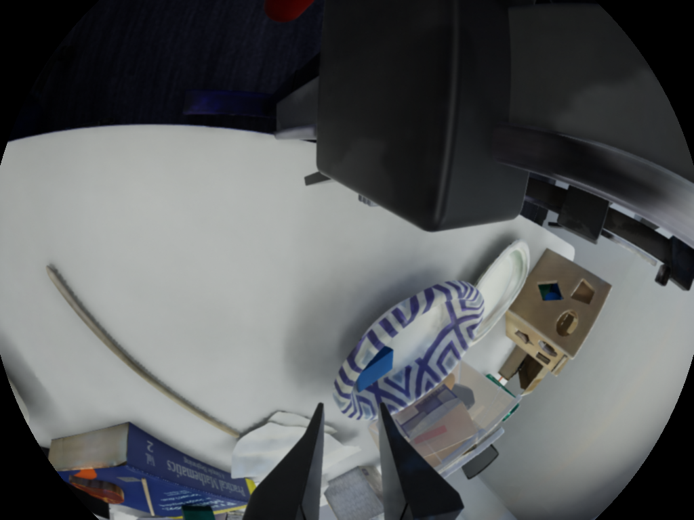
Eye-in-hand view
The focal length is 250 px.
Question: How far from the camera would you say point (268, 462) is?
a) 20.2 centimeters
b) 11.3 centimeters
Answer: a

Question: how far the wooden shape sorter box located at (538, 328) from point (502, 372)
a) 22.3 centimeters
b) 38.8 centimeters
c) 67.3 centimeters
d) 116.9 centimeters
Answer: b

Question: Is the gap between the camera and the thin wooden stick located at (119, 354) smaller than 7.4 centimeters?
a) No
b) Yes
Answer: a

